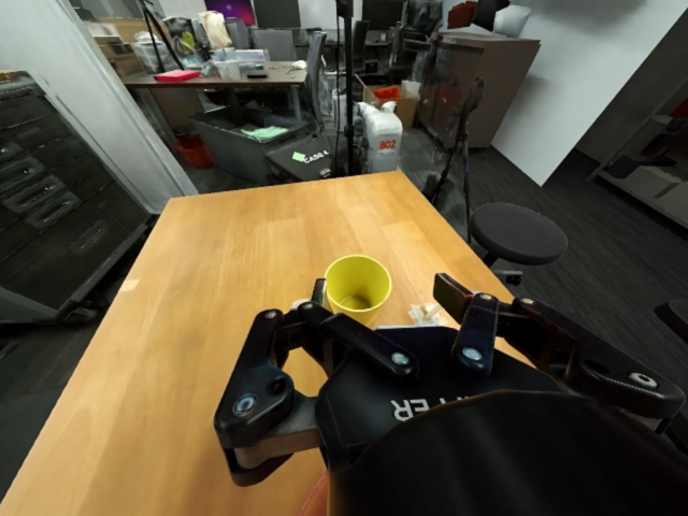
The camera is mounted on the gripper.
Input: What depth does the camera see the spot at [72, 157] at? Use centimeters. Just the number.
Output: 93.2
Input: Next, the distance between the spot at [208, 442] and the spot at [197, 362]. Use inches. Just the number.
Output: 3.4
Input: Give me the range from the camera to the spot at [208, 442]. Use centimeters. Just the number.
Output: 20.3
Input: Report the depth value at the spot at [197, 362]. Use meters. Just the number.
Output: 0.250
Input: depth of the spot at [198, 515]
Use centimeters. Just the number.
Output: 17.3
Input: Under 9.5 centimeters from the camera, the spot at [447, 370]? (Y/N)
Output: Y
